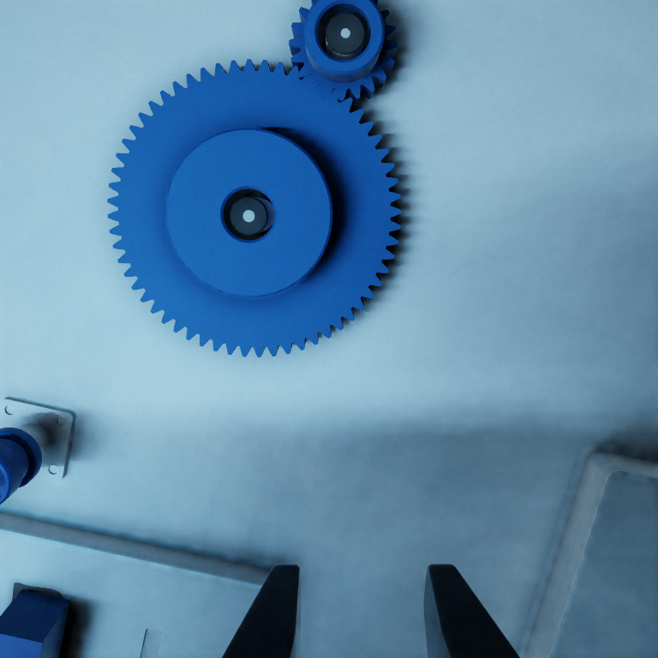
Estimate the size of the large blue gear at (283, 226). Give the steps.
Actual size ≈ 6.0 cm
Edges: (134, 139), (382, 285)
Size in the image = sqrt((382 - 134)^2 + (285 - 139)^2) = 288 px
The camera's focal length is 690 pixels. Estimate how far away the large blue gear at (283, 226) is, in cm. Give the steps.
Distance = focal length * actual size / size in the image = 690 * 6.0 / 288 = 14.4 cm
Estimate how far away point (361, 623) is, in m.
0.17
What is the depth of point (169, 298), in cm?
15.0
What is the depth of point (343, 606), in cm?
17.4
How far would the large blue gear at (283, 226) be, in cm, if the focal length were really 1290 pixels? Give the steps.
Distance = focal length * actual size / size in the image = 1290 * 6.0 / 288 = 26.9 cm
